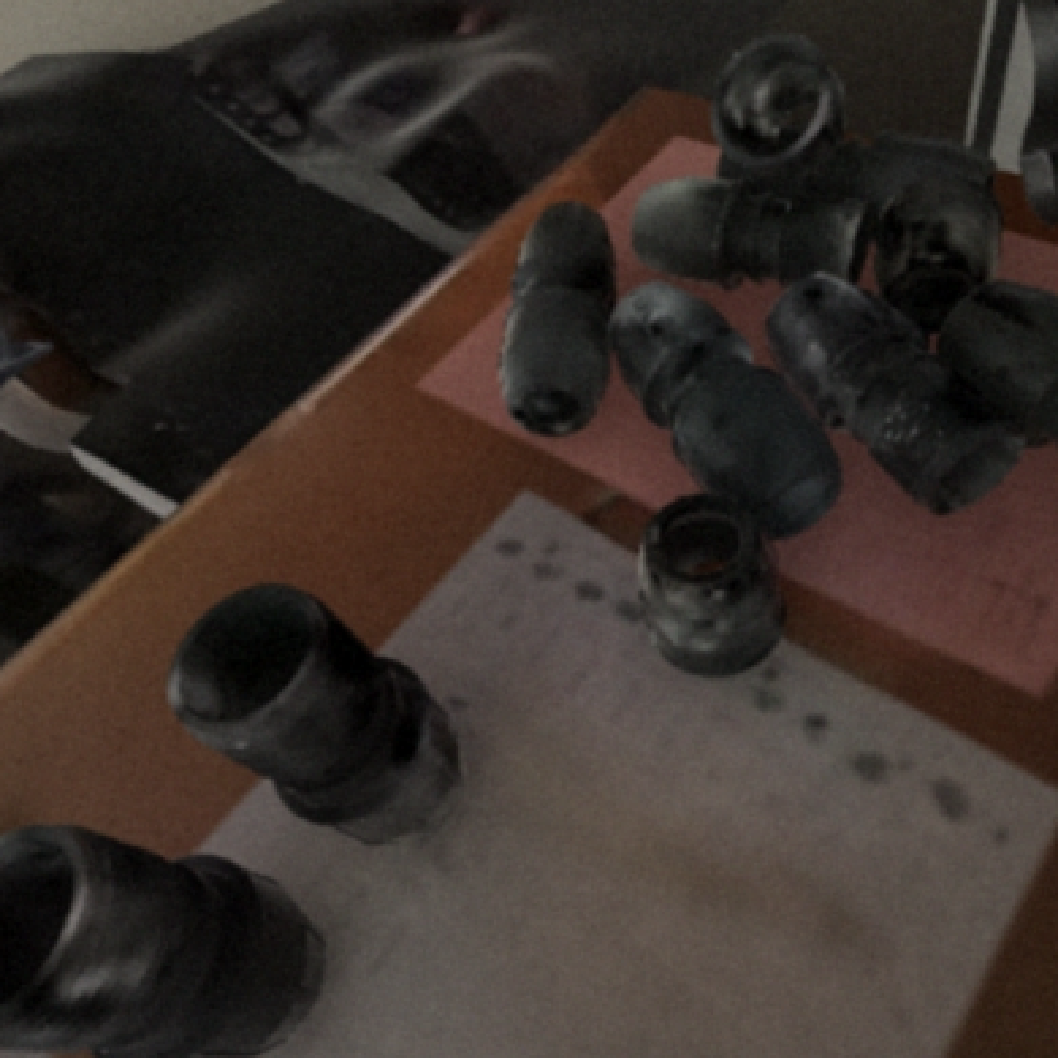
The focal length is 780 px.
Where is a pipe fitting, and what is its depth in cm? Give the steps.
Location: (356, 739)
Opposite edges: (274, 783), (371, 654)
Size in the image = sqrt((371 - 274)^2 + (783 - 654)^2) = 161 px
True size ≈ 3.7 cm
Depth = focal length * true size / size in the image = 780 * 3.7 / 161 = 17.9 cm
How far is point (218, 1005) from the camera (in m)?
0.18
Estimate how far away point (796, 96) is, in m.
0.33
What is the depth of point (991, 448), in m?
0.26
